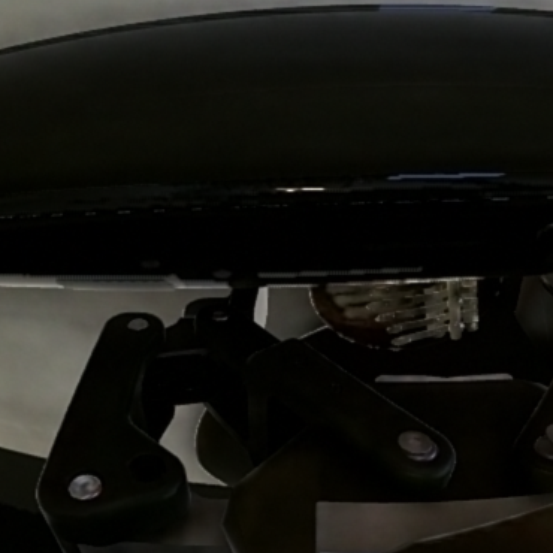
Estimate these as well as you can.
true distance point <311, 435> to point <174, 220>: 4.6 centimetres.
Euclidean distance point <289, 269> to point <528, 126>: 5.6 centimetres.
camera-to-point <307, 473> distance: 7.4 centimetres.
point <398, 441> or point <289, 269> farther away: Point <289, 269>.
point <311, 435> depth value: 8.2 centimetres.
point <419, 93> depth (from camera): 8.7 centimetres.
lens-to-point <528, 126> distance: 8.3 centimetres.
